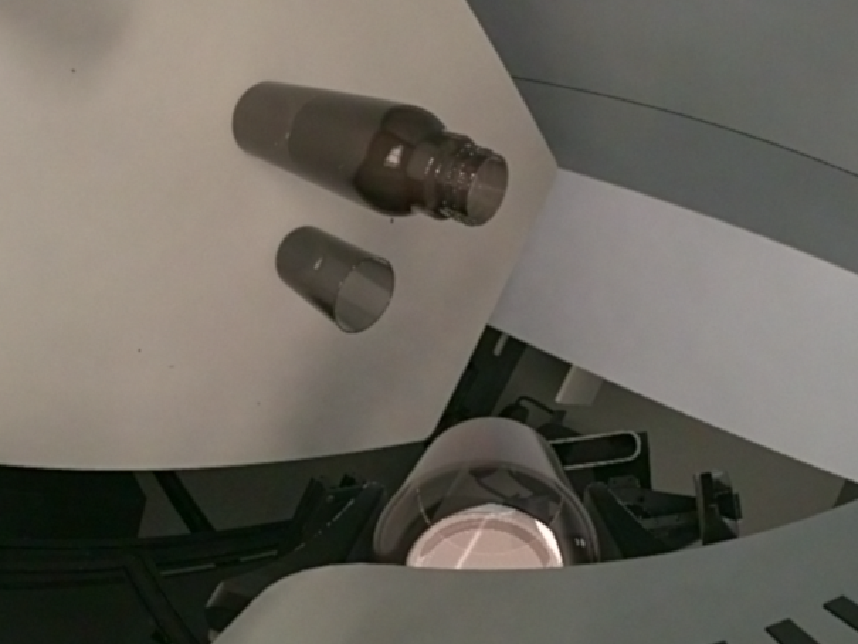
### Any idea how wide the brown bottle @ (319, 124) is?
about 61 millimetres

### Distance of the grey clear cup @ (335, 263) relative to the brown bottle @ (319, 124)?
about 135 millimetres

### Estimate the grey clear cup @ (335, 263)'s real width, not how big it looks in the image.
about 65 millimetres

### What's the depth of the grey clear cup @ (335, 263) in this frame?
about 340 millimetres

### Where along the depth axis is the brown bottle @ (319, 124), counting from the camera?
about 235 millimetres

